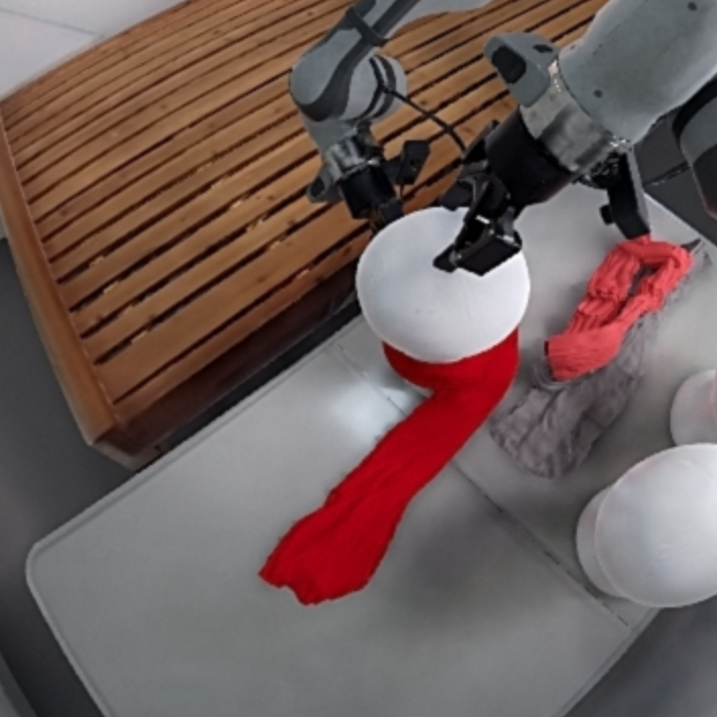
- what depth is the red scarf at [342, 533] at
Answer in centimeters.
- 68.2 cm
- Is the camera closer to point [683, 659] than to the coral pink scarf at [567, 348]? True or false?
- False
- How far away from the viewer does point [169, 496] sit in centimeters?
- 72.2 cm
